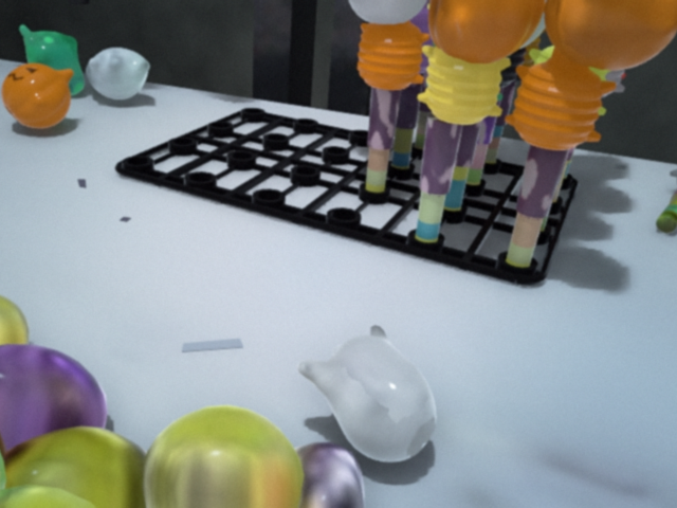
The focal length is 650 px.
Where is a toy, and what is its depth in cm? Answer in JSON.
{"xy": [383, 54], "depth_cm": 26.0}
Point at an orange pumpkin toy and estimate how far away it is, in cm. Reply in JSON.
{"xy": [35, 101], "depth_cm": 33.6}
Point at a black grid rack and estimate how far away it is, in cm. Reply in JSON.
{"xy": [395, 241], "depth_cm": 25.8}
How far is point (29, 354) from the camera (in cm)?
14.7
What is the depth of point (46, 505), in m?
0.108
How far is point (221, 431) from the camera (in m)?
0.130
